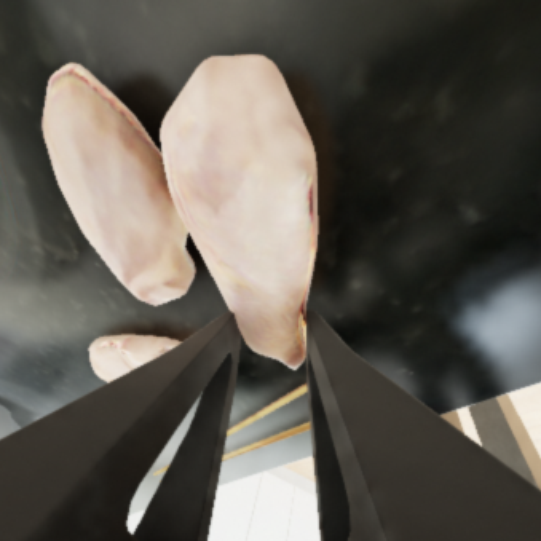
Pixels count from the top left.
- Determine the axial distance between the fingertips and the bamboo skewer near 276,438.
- Roughly 29 millimeters.
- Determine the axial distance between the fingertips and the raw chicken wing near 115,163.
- Roughly 6 millimeters.
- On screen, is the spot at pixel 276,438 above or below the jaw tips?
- Below.
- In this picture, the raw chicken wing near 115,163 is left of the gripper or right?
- Left.
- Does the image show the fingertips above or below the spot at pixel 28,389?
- Above.
